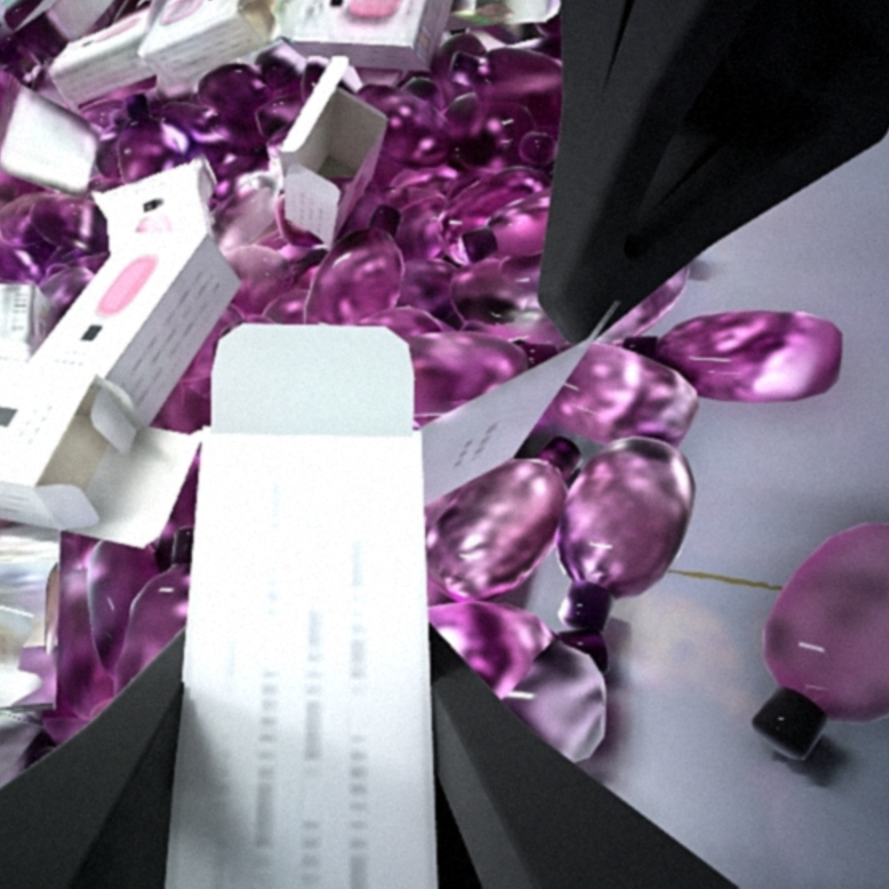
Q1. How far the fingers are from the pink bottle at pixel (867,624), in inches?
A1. ~6.7 in

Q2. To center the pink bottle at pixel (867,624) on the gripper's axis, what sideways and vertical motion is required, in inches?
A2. 5.7 in right and 2.2 in down

